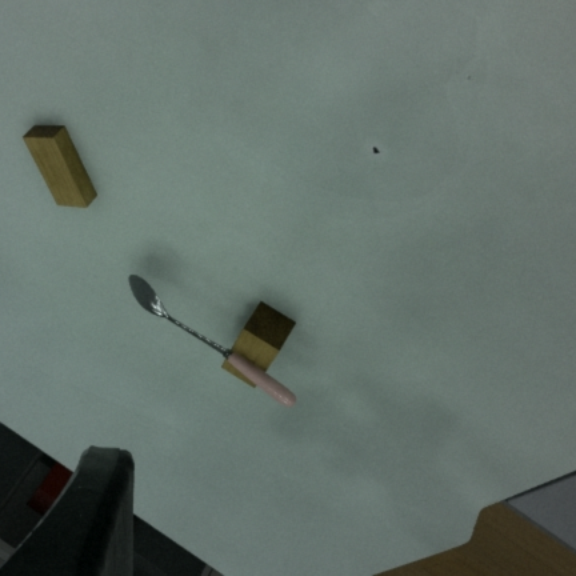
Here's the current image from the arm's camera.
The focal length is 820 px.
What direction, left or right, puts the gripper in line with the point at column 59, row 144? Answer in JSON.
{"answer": "left"}
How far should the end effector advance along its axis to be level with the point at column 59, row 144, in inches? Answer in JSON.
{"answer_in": 17}
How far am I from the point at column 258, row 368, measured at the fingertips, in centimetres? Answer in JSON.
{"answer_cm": 45}
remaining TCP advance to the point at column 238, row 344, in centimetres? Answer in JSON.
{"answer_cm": 41}
